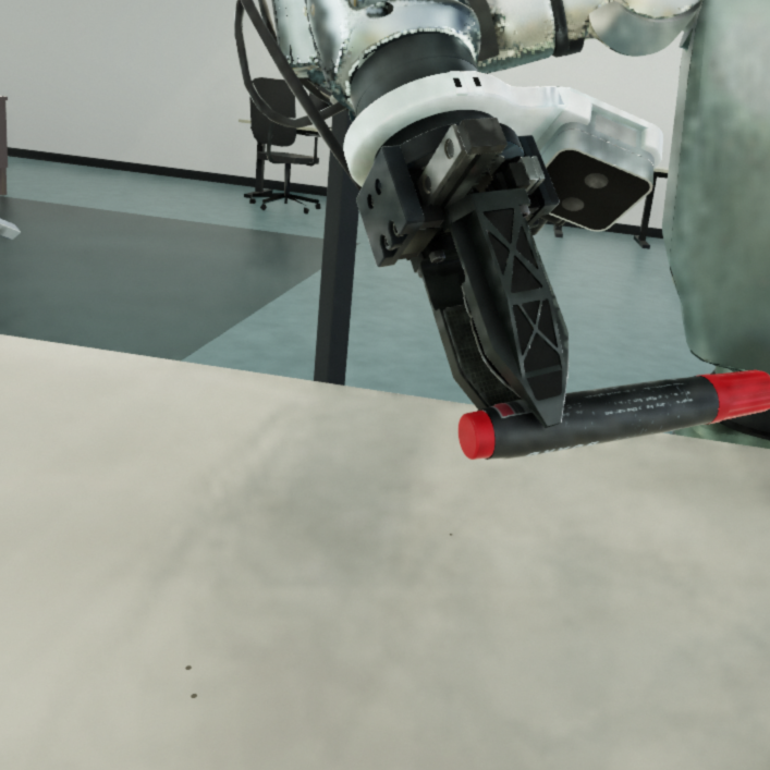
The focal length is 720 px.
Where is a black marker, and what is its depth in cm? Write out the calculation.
Pixel: (667, 412)
Opposite edges: (584, 391), (592, 445)
Apparent span = √((592 − 584)² + (445 − 391)²) = 55 px
Real span ≈ 1.8 cm
Depth = focal length × real span ÷ apparent span = 720 × 1.8 ÷ 55 = 23.6 cm
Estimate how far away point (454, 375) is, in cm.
25.0
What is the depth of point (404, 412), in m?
0.415
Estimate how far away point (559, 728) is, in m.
0.207
